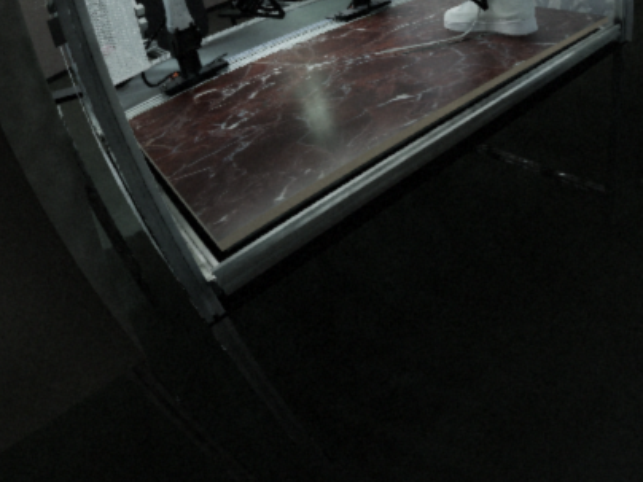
* **lens-to-white shoe at pixel 494,19 distance:** 0.98 m
* **z offset pixel 588,97 from pixel 379,10:** 0.69 m
* **pixel 237,315 distance from viewpoint:** 1.63 m
* **viewer distance to pixel 400,261:** 1.62 m
* **pixel 473,336 depth from viewpoint:** 1.30 m
* **range to pixel 608,172:** 1.29 m
* **pixel 392,379 observed depth:** 1.27 m
